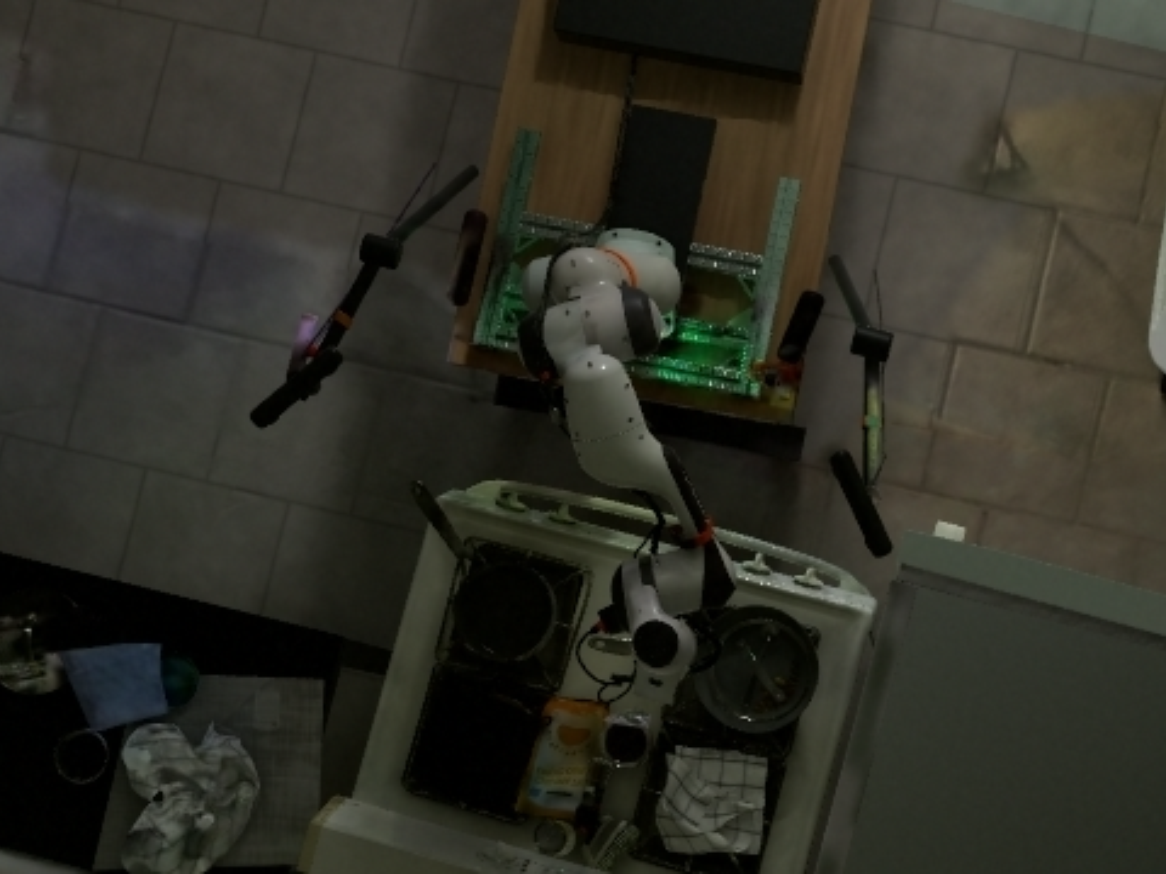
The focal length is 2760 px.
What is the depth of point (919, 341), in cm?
551.4
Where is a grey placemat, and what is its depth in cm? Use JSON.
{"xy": [265, 705], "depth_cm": 479.5}
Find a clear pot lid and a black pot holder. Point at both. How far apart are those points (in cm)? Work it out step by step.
Clear pot lid: at (751, 680), depth ≈ 449.1 cm
Black pot holder: at (494, 744), depth ≈ 453.5 cm
Gap across the image ≈ 43.4 cm
Depth gap = 453.5 - 449.1 = 4.4 cm
Distance = √(gap across the image² + depth gap²) = √(43.4² + 4.4²) = 43.6 cm
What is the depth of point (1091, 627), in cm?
390.5
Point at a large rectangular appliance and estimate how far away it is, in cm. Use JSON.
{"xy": [1138, 615], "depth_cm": 389.6}
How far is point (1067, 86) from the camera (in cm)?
554.5
